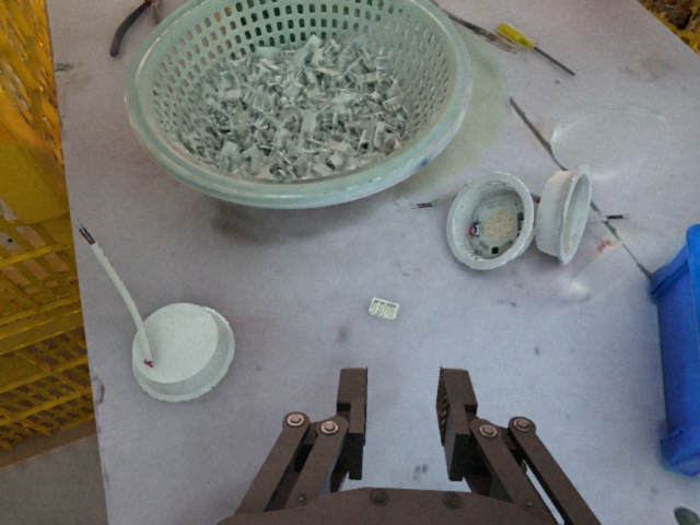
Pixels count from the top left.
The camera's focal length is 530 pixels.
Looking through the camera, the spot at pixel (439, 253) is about 41.6 centimetres away.
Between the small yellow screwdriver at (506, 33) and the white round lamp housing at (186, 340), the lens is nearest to the white round lamp housing.
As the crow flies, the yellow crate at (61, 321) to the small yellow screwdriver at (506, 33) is 76.2 centimetres.
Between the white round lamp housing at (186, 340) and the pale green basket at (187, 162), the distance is 12.1 centimetres.
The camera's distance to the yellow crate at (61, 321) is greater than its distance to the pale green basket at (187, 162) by 49.0 centimetres.
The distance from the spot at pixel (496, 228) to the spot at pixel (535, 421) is 14.4 centimetres.
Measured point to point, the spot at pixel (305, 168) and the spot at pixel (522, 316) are 20.5 centimetres apart.
